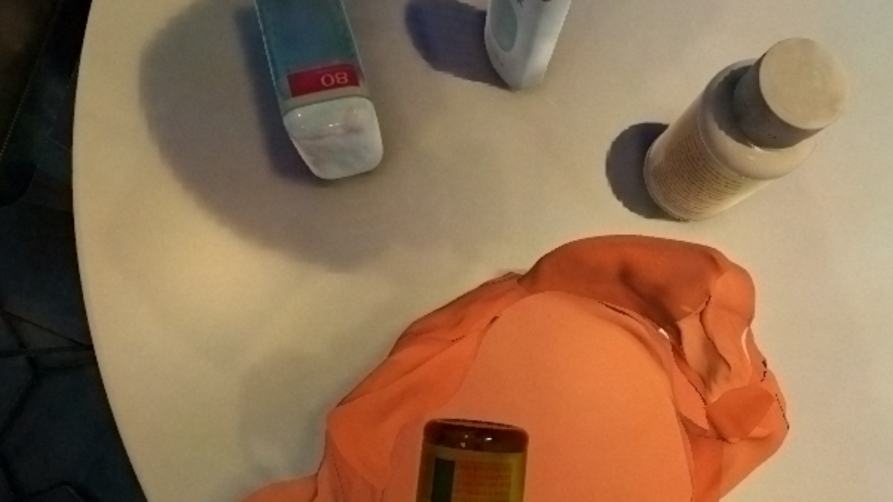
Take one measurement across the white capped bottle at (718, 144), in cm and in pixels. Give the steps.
Real size ≈ 5.3 cm
Opposite edges: (687, 107), (757, 191)
Size in the image = sqrt((757 - 687)^2 + (191 - 107)^2) = 109 px
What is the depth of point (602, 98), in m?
0.303
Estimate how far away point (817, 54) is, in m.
0.209
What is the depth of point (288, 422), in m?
0.262
